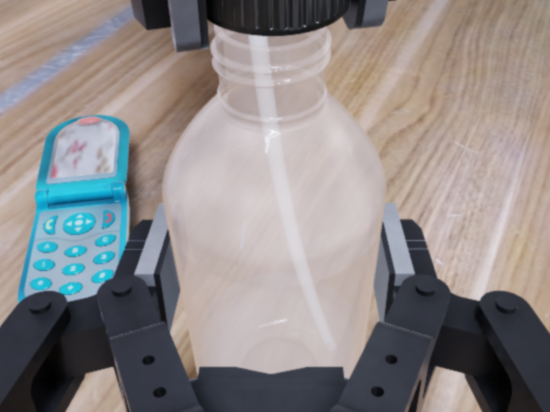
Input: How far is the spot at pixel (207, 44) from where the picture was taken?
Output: 12.2 centimeters.
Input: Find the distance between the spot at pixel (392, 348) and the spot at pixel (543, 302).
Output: 21.8 centimeters.
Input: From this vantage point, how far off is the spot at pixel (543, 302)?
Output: 30.8 centimeters.
